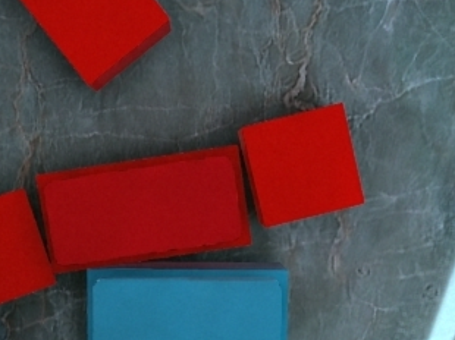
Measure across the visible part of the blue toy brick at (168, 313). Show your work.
Real size ≈ 6.2 cm
Edges: (86, 313), (287, 313)
Size in the image = 287 - 86 = 201 px
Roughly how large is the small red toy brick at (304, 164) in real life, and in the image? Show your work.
Real size ≈ 3.3 cm
Edges: (248, 178), (353, 153)
Size in the image = sqrt((353 - 248)^2 + (178 - 153)^2) = 108 px
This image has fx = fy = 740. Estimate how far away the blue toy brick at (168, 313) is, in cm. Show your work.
Depth = focal length * real size / size in the image = 740 * 6.2 / 201 = 22.8 cm
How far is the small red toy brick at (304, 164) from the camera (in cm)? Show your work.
Depth = focal length * real size / size in the image = 740 * 3.3 / 108 = 22.6 cm
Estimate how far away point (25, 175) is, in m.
0.249
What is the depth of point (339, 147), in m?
0.224
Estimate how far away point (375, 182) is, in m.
0.249
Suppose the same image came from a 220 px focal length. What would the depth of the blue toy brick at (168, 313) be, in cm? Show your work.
Depth = focal length * real size / size in the image = 220 * 6.2 / 201 = 6.8 cm
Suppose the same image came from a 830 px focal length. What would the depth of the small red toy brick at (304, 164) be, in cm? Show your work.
Depth = focal length * real size / size in the image = 830 * 3.3 / 108 = 25.4 cm
